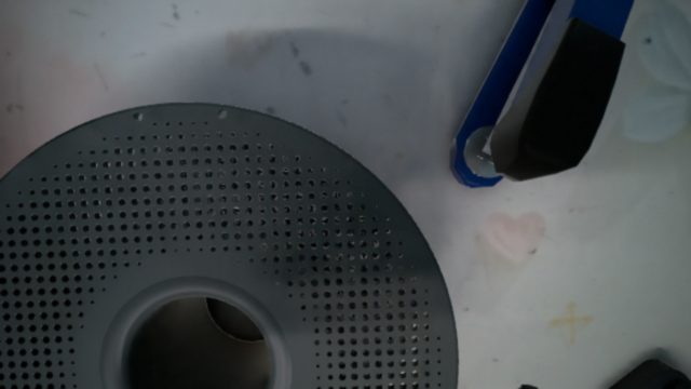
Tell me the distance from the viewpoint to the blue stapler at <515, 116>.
0.119 m
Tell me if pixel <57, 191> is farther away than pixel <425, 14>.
no
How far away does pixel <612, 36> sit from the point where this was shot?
0.117 m
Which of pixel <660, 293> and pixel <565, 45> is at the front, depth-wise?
pixel <565, 45>
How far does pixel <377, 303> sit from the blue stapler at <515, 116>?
0.123 m
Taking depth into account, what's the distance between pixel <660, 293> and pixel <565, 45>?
0.174 m
